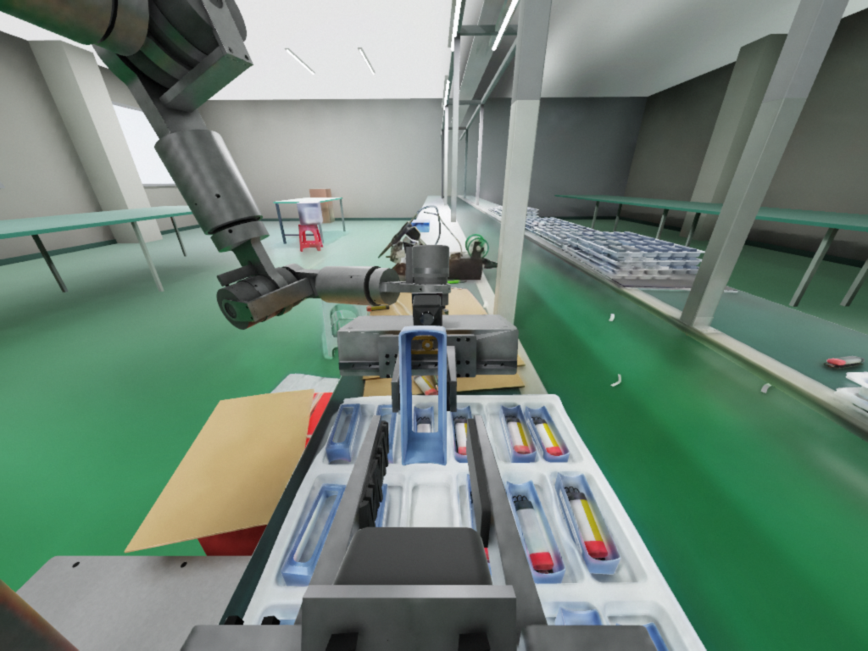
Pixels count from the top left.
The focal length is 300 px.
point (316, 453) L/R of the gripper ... left
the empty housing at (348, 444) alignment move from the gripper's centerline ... 3.7 inches to the left and 6.0 inches down
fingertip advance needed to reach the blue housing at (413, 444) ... 1.5 inches
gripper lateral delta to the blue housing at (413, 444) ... 0.4 inches to the left
